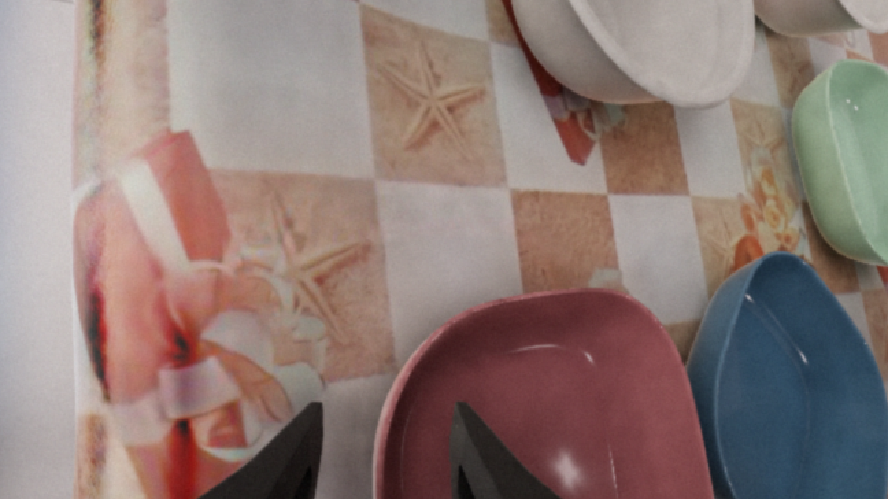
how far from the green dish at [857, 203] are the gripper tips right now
420 mm
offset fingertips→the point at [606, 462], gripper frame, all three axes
Right: 90 mm / down: 67 mm / forward: 49 mm
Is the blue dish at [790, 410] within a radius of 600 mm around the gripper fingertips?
Yes
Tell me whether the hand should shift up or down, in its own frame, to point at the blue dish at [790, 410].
Down
